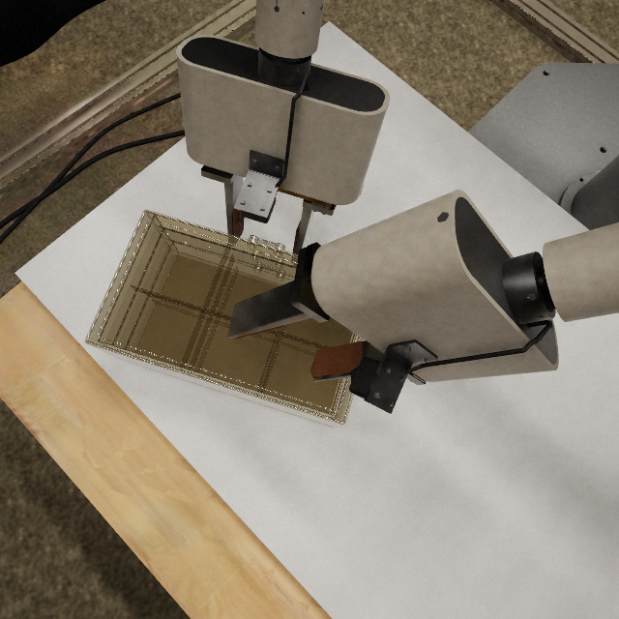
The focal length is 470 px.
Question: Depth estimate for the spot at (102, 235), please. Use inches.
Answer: About 21.0 inches from the camera.

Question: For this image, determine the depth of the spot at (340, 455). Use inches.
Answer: That's 18.9 inches.

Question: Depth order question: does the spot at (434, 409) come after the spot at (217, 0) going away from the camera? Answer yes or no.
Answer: No.

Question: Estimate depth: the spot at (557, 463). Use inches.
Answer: Somewhere near 19.1 inches.

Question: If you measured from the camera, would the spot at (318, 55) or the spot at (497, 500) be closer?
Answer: It's the spot at (497, 500).

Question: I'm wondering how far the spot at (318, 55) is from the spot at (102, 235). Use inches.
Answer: Somewhere around 14.0 inches.

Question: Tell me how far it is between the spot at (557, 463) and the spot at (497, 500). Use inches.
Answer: They're about 2.9 inches apart.

